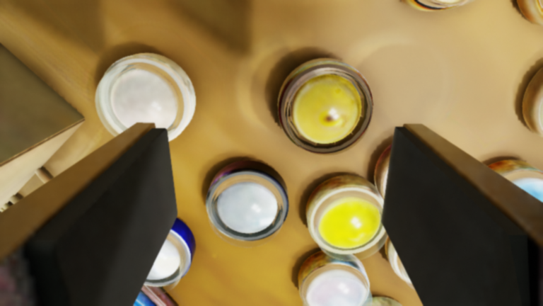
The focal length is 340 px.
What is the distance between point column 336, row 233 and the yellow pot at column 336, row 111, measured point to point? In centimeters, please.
about 5.7 centimeters
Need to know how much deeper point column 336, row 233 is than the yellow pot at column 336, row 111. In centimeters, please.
about 2.2 centimeters
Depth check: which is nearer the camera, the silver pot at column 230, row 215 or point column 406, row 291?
the silver pot at column 230, row 215
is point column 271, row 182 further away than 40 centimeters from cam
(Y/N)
N
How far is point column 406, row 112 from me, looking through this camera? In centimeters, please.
about 14.8 centimeters
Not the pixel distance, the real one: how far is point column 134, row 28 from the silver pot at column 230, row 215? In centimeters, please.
about 8.7 centimeters
